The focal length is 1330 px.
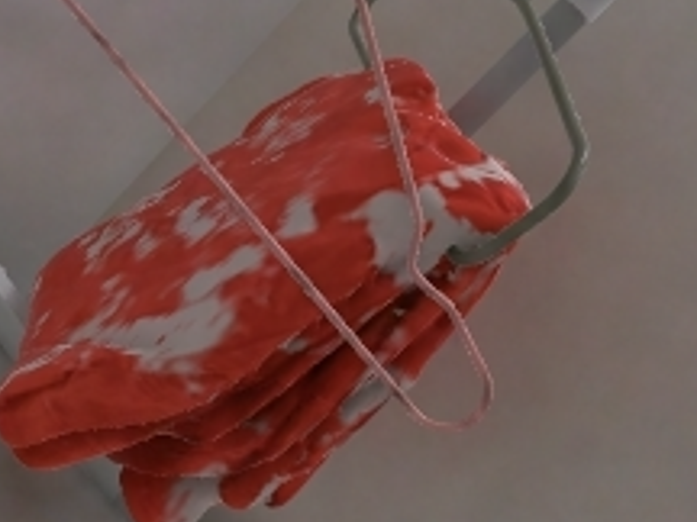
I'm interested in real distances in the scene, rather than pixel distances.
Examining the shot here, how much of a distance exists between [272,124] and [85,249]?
5.36 inches

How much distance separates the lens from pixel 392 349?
2.134ft

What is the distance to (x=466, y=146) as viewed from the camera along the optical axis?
671mm

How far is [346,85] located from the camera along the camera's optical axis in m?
0.776

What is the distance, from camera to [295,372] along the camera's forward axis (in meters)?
0.643

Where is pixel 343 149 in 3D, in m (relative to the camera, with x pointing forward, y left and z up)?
(0.693, 0.004, 0.056)

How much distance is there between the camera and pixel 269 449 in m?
0.656

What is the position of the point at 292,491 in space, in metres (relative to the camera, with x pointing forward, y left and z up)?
(0.735, 0.032, -0.129)

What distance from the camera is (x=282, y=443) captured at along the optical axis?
657 mm

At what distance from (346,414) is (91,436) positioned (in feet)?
0.424

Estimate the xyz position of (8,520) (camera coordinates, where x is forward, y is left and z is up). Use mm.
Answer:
(731, 193, -147)

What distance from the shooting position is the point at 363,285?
636 mm

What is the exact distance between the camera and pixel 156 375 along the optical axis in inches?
25.34

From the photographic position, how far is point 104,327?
707 millimetres
